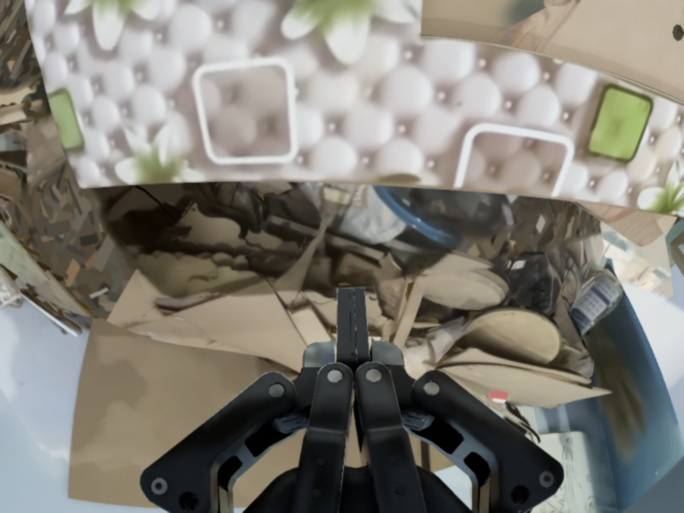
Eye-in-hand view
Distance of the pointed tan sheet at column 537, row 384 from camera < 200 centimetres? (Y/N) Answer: Y.
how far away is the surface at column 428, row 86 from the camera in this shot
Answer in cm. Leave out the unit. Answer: 21.5
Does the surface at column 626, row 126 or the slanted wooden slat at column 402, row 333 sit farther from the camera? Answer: slanted wooden slat at column 402, row 333
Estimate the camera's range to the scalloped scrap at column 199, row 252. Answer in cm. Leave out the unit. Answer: 76.0
